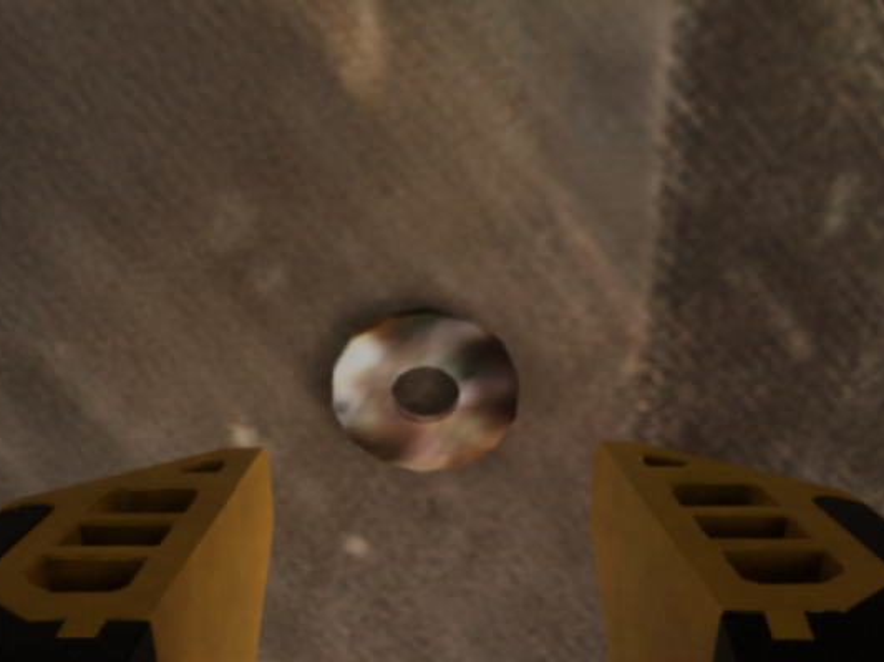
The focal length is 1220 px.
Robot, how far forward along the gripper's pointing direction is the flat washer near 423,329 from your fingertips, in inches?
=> About 1.0 inches along the axis.
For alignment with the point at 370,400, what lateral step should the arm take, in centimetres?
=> From here, 1.0 centimetres left.
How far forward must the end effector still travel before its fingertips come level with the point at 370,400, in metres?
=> It's 0.026 metres.
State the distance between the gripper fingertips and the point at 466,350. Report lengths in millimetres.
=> Around 27 millimetres, I'd say.
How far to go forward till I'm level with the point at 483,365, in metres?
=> Looks like 0.026 metres.
